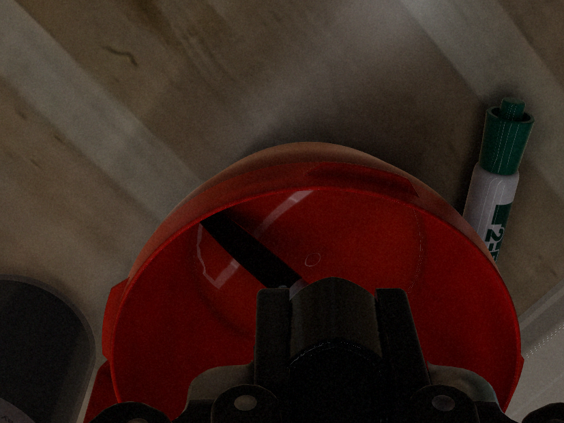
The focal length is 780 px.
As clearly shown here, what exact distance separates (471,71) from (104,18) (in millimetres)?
140

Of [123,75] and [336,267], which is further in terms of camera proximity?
[336,267]

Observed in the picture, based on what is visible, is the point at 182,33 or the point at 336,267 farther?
the point at 336,267

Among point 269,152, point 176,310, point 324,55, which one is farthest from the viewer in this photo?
point 176,310

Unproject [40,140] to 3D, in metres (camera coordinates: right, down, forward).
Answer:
(-0.096, -0.028, 0.310)

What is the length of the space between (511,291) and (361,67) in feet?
0.403

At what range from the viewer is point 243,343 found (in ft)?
1.127

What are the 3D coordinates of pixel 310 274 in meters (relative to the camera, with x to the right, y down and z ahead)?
(0.012, 0.027, 0.332)

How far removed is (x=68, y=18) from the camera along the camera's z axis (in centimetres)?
28.8

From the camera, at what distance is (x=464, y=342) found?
11.89 inches

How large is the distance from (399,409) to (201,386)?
3.8 centimetres

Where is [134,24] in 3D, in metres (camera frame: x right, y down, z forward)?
(-0.055, -0.069, 0.289)

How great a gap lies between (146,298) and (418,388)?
0.167 metres

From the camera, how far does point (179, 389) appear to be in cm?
30.7

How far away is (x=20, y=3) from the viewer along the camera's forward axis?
0.938 ft

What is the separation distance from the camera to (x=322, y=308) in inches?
6.19

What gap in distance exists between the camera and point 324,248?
32.6 cm

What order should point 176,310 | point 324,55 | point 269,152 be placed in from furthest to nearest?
1. point 176,310
2. point 324,55
3. point 269,152

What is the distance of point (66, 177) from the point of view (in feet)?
1.042

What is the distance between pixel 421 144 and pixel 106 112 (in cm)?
12.4

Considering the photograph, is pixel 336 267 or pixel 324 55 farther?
pixel 336 267

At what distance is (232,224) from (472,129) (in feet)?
0.333

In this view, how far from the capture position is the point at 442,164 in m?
0.316
